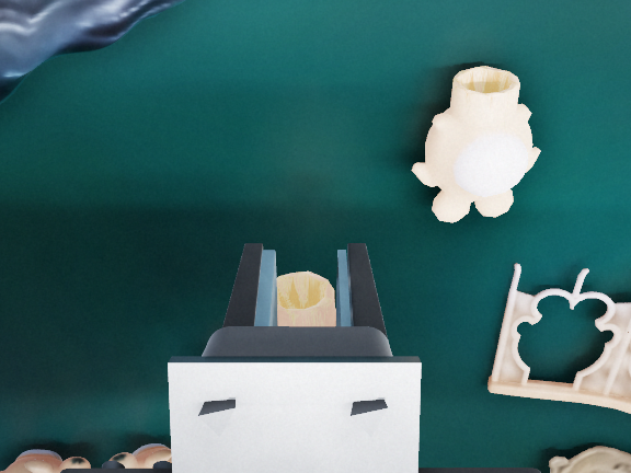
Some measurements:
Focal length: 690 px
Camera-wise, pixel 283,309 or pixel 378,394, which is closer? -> pixel 378,394
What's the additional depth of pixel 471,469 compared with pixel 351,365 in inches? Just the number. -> 1.3
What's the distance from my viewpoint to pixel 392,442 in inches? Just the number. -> 3.0
